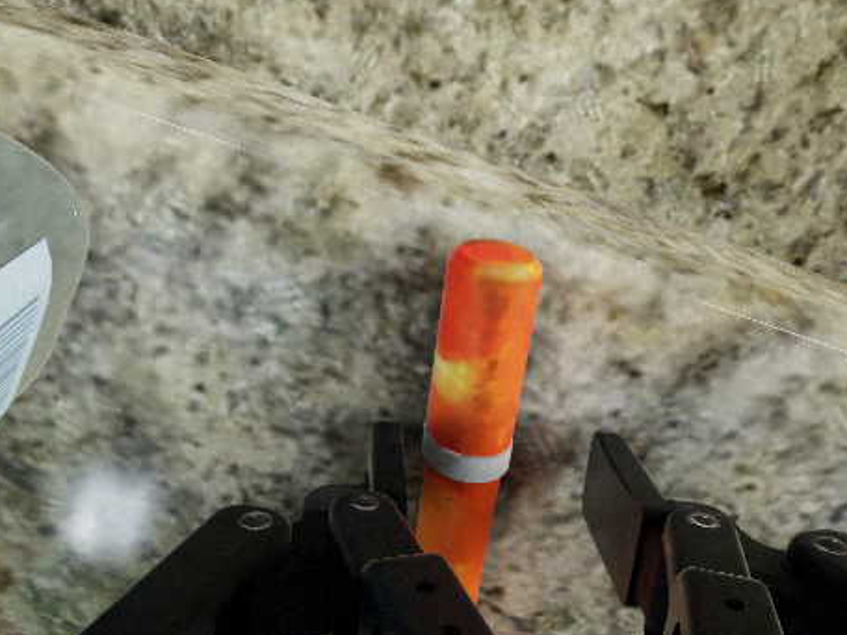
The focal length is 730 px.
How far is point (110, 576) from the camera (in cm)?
20.8
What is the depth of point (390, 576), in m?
0.096
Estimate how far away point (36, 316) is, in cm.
13.4
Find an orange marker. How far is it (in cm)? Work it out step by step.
Location: (456, 479)
Edges: (420, 507), (491, 522)
Size in pixels = √((491 − 420)² + (522 − 507)²) = 73 px
True size ≈ 1.7 cm
Depth = focal length × true size / size in pixels = 730 × 1.7 / 73 = 17.0 cm
